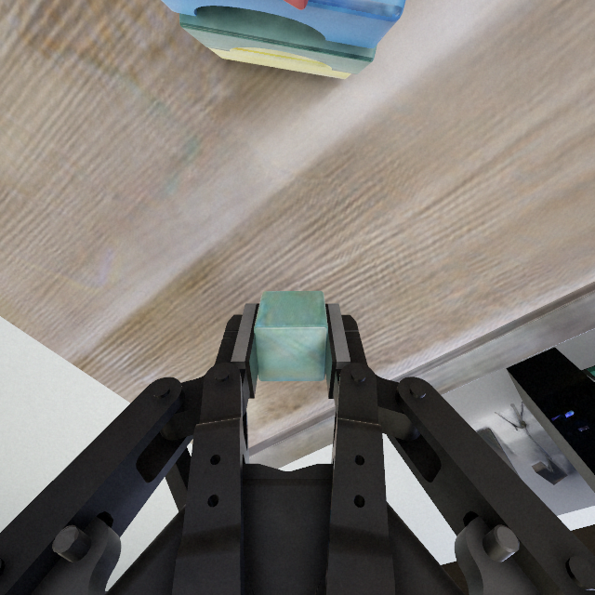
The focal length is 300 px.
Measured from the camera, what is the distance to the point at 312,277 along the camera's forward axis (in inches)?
7.84

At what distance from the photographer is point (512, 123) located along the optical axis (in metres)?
0.153

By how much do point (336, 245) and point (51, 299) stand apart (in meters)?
0.201

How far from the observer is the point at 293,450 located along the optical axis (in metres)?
0.280

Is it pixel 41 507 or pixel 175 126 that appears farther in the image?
pixel 175 126

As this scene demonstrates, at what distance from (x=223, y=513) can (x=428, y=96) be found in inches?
7.35

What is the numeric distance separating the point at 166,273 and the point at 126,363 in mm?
94

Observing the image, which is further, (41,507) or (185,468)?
(185,468)

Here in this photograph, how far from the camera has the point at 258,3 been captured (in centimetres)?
7.0

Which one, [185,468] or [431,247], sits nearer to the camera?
[431,247]

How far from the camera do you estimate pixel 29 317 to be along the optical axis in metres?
0.218

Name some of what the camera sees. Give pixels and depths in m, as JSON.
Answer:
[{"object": "green cube", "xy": [298, 332], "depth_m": 0.118}]

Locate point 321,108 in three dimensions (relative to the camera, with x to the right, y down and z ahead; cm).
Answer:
(1.2, -9.5, 15.1)

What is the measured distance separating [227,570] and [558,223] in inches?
9.08

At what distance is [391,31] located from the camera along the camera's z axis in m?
0.136

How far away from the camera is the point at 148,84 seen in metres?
0.146

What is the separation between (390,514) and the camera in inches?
2.77

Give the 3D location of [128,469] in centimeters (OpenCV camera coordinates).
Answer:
(-4.6, 4.7, 8.1)
